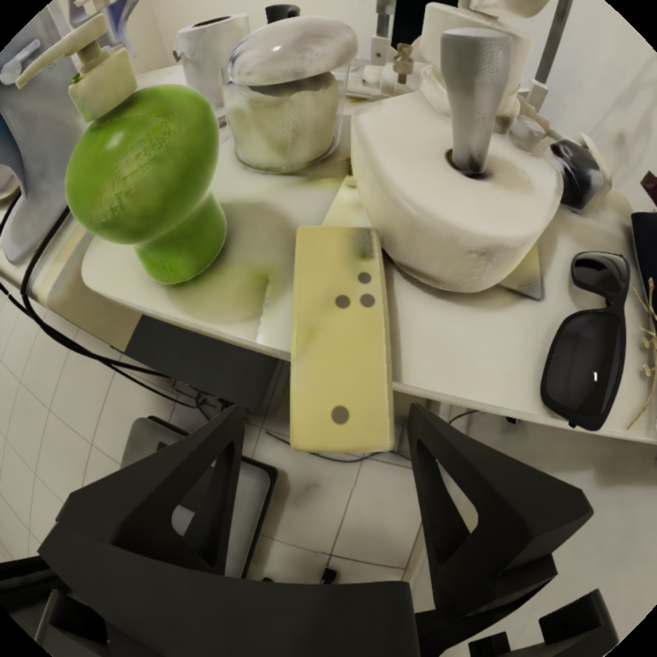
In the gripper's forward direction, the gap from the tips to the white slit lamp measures 5.8 cm.
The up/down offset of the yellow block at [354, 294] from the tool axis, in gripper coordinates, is 3.8 cm up.
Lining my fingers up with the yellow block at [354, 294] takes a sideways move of 1.3 cm to the right.
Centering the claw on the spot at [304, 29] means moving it 1.2 cm to the left and 19.0 cm up.
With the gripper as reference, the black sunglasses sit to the right.
